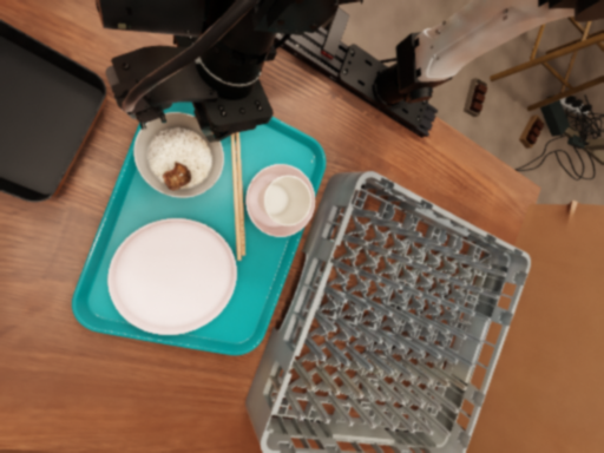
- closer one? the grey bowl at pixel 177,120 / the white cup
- The grey bowl.
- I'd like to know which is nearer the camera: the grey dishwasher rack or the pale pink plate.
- The pale pink plate.
